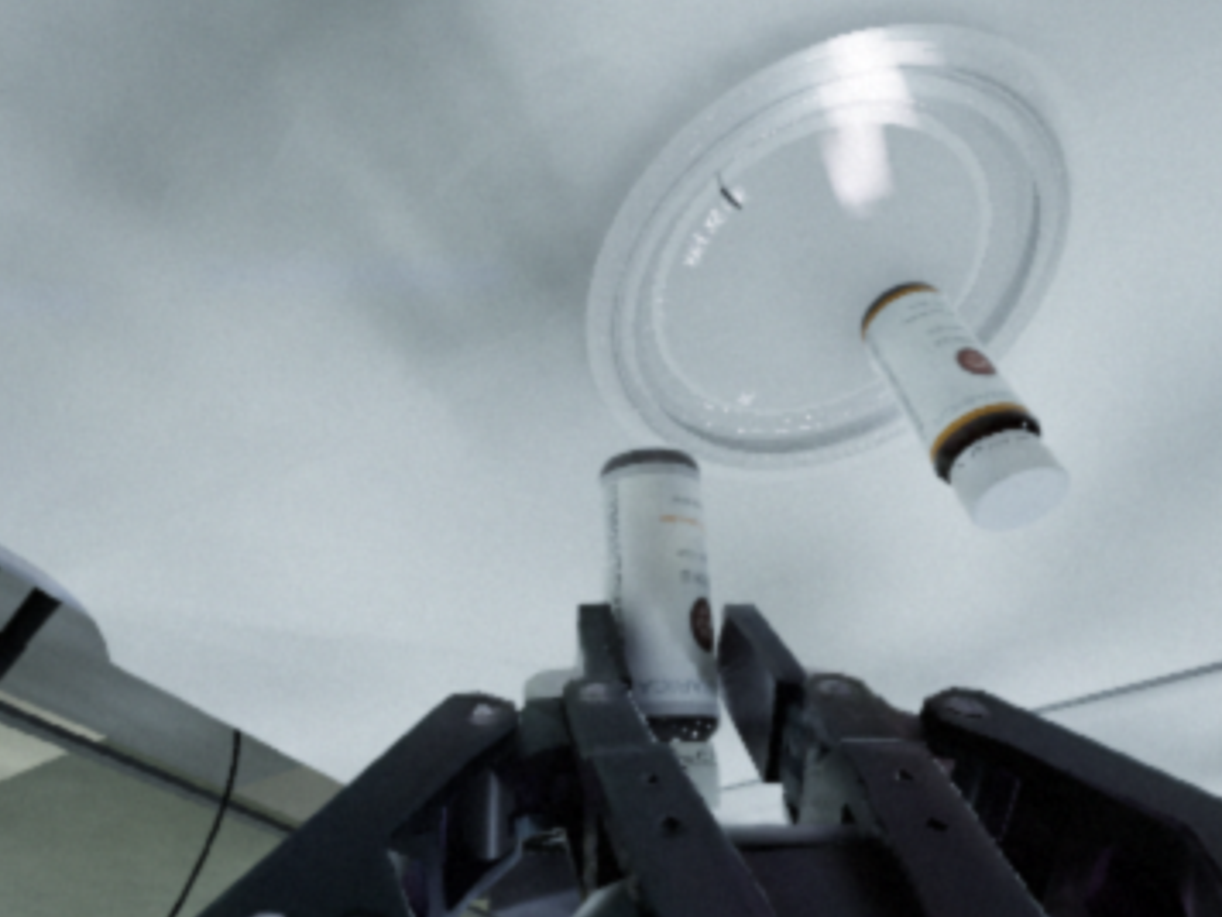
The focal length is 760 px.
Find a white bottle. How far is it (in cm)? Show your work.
Position in the image: (640, 568)
Edges: (604, 600), (709, 591)
Apparent size = √((709 − 604)² + (600 − 591)²) = 105 px
Physical size ≈ 2.3 cm
Distance from the camera = focal length × physical size / apparent size = 760 × 2.3 / 105 = 16.6 cm
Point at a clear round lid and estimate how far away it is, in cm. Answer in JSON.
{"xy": [791, 211], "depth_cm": 20.1}
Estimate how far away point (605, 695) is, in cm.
12.2
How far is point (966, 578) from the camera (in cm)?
33.4
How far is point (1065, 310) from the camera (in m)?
0.232
